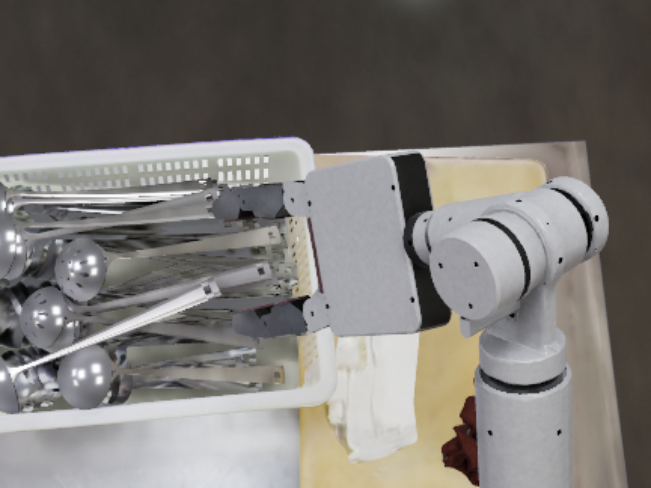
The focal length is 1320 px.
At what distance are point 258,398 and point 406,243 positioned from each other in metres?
0.426

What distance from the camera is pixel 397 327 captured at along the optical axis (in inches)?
44.57

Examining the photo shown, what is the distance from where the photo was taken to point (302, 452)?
1.545 metres

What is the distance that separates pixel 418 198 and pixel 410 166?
2.8 cm

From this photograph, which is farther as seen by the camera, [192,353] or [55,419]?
[192,353]

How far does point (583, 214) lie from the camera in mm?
957

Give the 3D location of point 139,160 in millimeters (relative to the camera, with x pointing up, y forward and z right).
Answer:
(97, 1527, -216)

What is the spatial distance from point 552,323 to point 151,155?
694mm

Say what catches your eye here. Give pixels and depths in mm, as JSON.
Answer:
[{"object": "silver solid ladle", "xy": [79, 368], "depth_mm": 1416}]

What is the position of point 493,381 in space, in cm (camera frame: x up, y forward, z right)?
(-10.4, 98.9, 12.6)

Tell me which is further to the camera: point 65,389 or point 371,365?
point 371,365

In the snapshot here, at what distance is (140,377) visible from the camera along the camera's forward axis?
152.1cm

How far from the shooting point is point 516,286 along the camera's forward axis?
0.910 m

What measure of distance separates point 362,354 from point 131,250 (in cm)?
30.0

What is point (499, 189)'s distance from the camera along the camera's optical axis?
1649mm

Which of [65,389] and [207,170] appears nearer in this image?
[65,389]

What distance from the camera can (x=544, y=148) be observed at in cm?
169.6

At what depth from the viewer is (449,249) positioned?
918 millimetres
